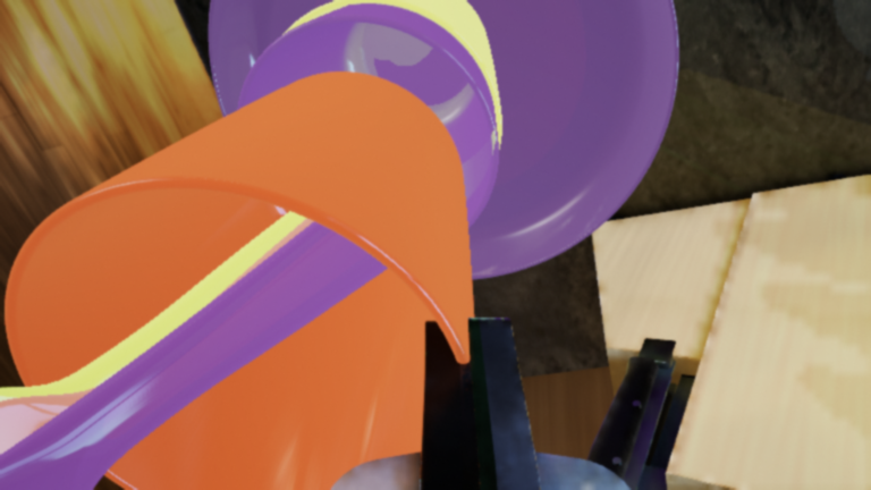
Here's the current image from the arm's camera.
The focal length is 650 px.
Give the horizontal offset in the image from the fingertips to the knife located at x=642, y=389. Around 7.6 centimetres right.
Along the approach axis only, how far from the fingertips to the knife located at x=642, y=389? Around 10.6 centimetres to go.
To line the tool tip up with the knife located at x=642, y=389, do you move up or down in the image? Down.
